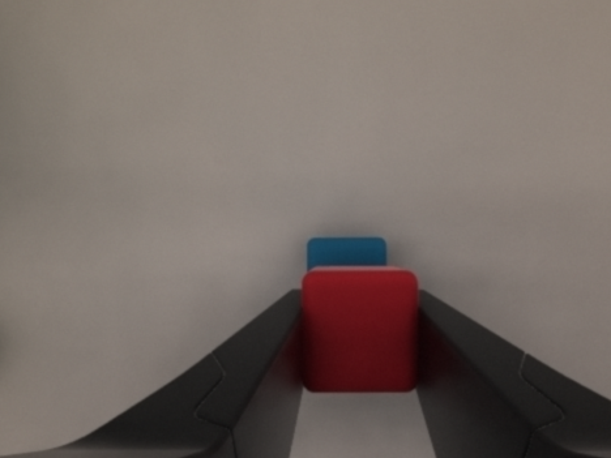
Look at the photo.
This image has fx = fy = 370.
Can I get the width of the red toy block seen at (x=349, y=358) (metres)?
0.024
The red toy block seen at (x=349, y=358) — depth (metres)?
0.076
